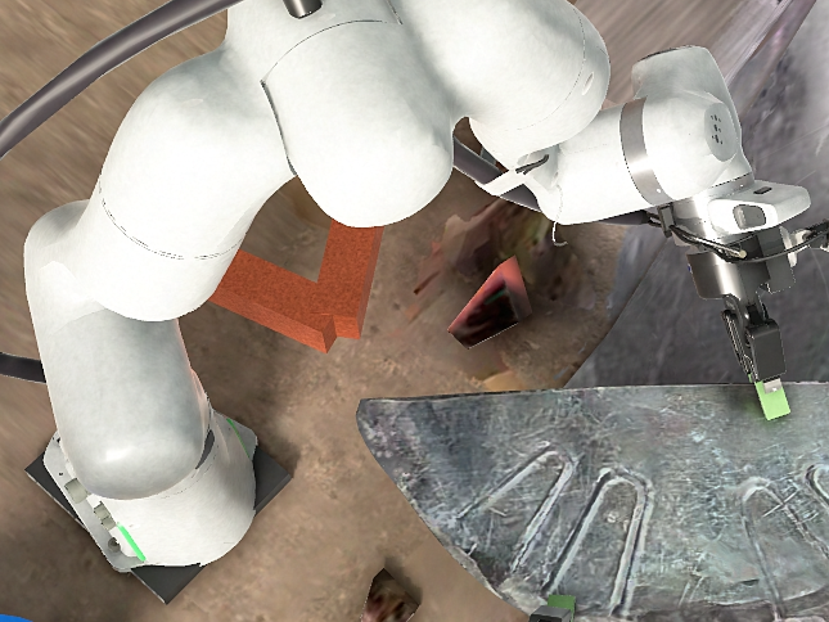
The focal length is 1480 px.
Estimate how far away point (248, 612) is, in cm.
142.4
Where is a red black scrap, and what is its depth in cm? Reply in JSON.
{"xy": [500, 293], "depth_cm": 156.1}
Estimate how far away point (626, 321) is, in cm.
157.6
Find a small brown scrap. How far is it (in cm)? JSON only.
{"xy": [388, 607], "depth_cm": 140.3}
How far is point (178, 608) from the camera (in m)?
1.426
